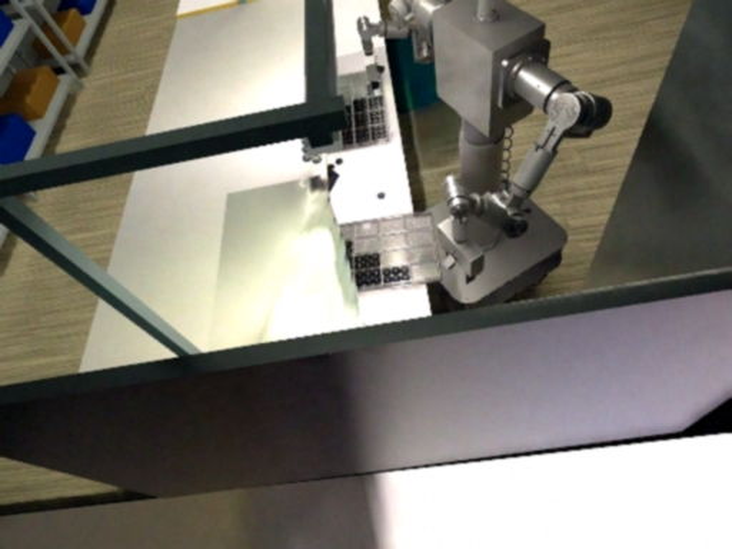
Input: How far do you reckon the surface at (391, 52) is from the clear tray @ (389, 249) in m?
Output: 2.62 m
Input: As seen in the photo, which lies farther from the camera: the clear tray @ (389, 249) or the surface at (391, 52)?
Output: The surface at (391, 52)
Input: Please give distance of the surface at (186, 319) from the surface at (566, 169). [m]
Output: 2.38 m
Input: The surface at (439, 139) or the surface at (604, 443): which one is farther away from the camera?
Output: The surface at (439, 139)
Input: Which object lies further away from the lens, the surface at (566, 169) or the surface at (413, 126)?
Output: The surface at (413, 126)
